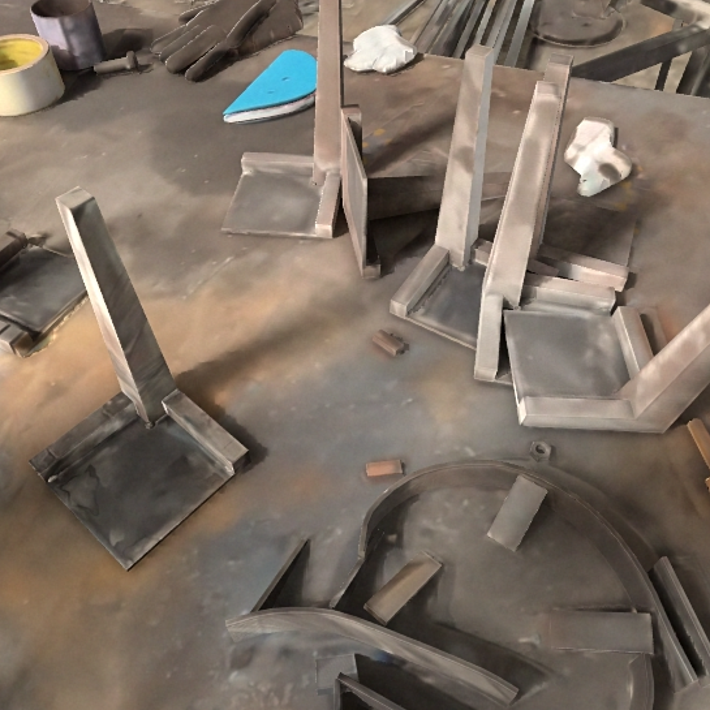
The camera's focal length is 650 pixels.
Give the range difference of the dark work glove at (265,24) relative to point (454,689). Report lengths in cm.
Answer: 49.7
Let me know the depth of the metal bracket at (140,463). Report lengths in cm.
Answer: 47.9
closer one? point (233,137) / point (304,455)
Answer: point (304,455)
How far away does point (276,532) sit from the point where this was shot? Report lengths in cm.
Answer: 44.9
